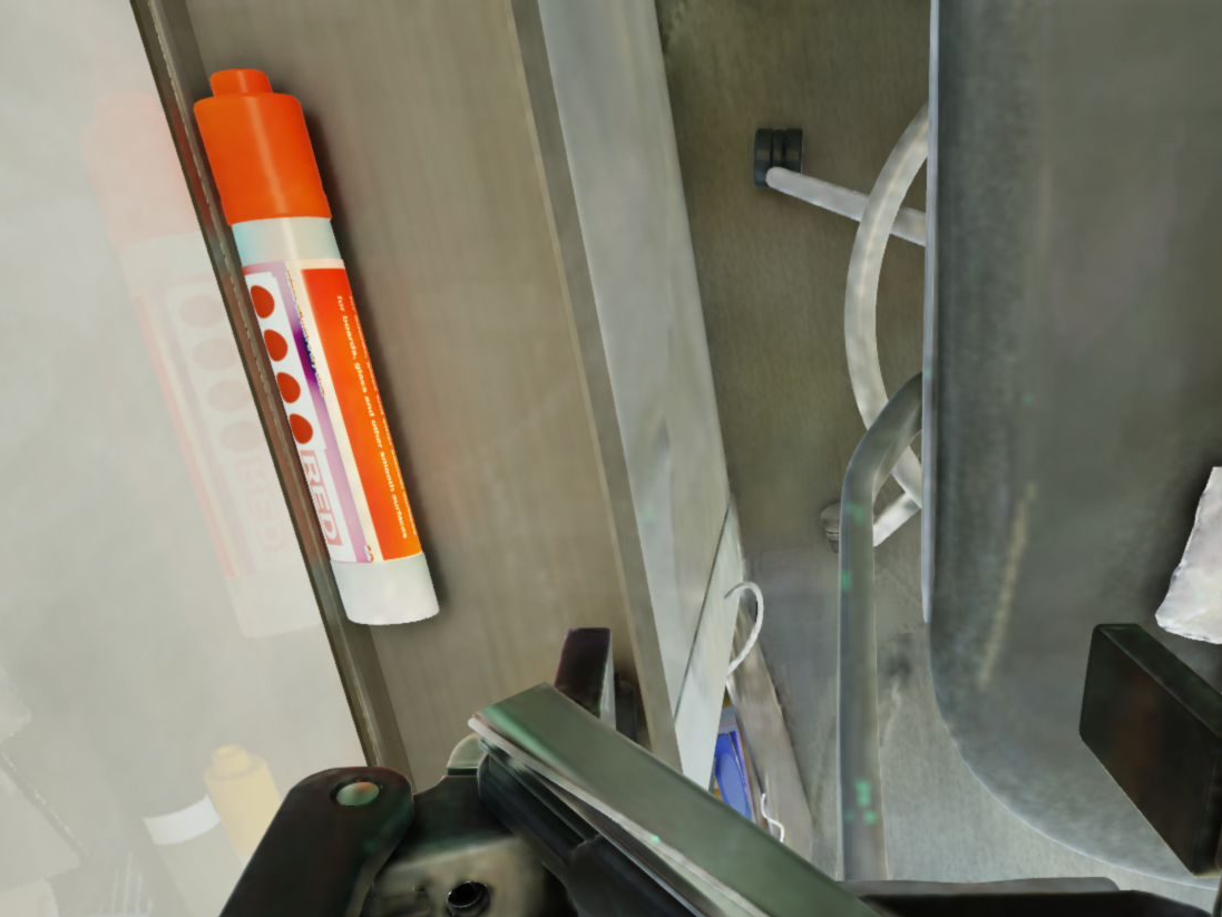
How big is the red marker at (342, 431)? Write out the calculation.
Real size ≈ 9.6 cm
Edge pixels: (278, 218), (400, 622)
Size in the image = √((400 - 278)² + (622 - 218)²) = 422 px
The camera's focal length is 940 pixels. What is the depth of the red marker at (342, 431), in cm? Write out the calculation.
Depth = focal length × real size / size in the image = 940 × 9.6 / 422 = 21.4 cm
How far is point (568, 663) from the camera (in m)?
0.14
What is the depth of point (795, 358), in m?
1.09
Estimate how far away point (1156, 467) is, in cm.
34.9
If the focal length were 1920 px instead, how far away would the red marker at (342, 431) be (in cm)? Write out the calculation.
Depth = focal length × real size / size in the image = 1920 × 9.6 / 422 = 43.7 cm
